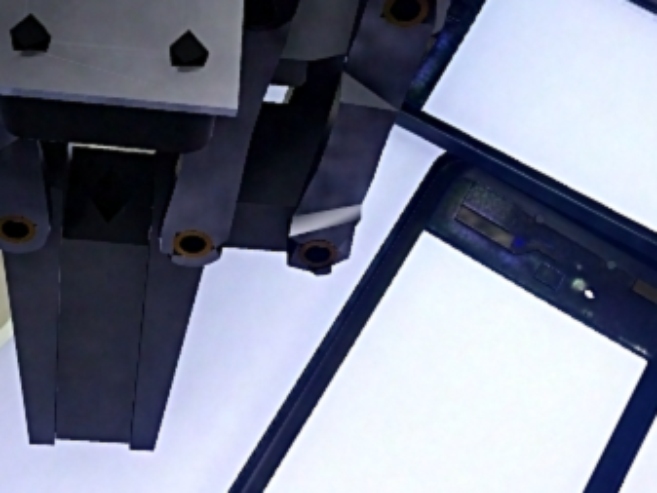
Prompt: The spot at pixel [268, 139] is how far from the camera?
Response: around 228mm

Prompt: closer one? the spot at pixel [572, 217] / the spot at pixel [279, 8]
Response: the spot at pixel [279, 8]

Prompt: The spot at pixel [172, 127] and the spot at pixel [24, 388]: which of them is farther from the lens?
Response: the spot at pixel [24, 388]

